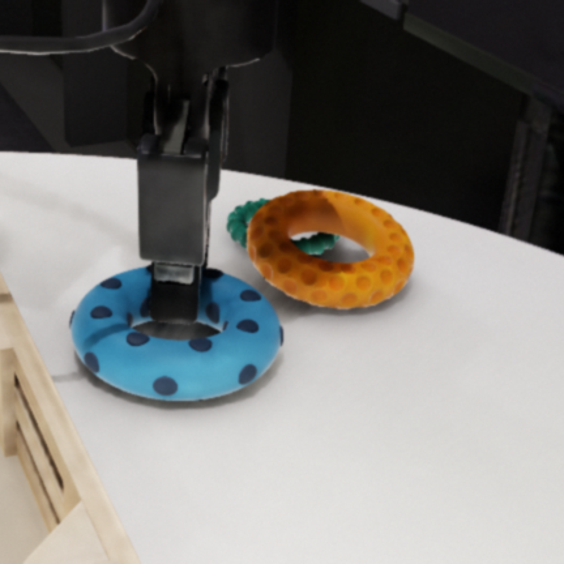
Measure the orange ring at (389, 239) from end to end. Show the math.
Physical size: about 8.7 cm
Edges: (249, 222), (409, 275)
Apparent size = sqrt((409 - 249)^2 + (275 - 222)^2) = 169 px
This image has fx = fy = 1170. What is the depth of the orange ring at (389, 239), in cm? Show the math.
Depth = focal length * physical size / apparent size = 1170 * 8.7 / 169 = 60.2 cm
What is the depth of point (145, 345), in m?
0.507
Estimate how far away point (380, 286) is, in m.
0.587
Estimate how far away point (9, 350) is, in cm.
45.0
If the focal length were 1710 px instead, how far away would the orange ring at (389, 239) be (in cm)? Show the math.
Depth = focal length * physical size / apparent size = 1710 * 8.7 / 169 = 88.0 cm
